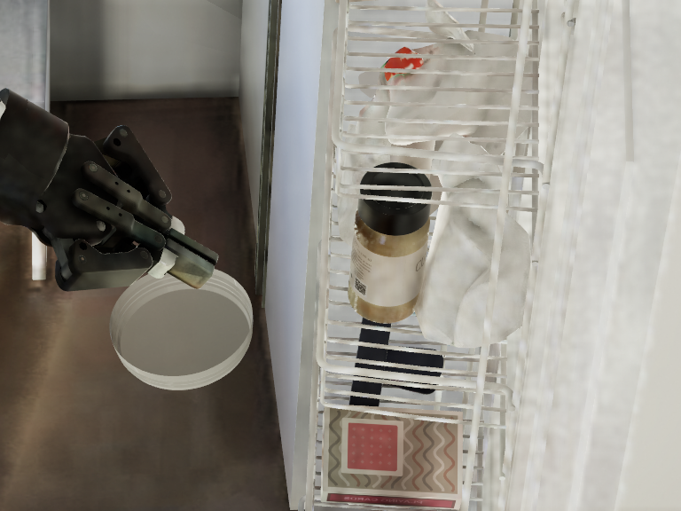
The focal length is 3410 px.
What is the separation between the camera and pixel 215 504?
11.790 feet

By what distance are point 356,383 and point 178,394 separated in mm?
1392

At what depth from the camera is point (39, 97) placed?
11.685ft

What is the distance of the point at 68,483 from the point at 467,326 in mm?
1589

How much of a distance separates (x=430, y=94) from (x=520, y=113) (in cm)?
5.7

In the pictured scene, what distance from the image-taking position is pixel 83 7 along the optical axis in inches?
151.34

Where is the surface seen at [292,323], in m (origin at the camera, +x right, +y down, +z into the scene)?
(-0.049, 0.069, 3.467)

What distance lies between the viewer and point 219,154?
3.914 meters

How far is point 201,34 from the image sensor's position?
389.3cm

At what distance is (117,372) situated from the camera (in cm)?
369.9

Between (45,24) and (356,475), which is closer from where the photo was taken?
(356,475)

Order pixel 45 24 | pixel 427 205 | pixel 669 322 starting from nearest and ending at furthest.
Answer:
pixel 669 322 → pixel 427 205 → pixel 45 24

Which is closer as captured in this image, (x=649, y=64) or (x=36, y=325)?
(x=649, y=64)

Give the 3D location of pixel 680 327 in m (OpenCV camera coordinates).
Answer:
(0.131, 0.028, 1.317)

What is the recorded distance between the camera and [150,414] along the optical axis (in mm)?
3665

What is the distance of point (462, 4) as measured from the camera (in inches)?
120.38

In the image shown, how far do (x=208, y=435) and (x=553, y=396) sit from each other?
6.144 feet

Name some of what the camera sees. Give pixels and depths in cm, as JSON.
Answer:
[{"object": "spice jar", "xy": [371, 286], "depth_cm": 209.0}, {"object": "clear container", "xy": [149, 327], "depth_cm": 218.0}, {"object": "white closet door", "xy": [643, 140], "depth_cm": 138.1}]
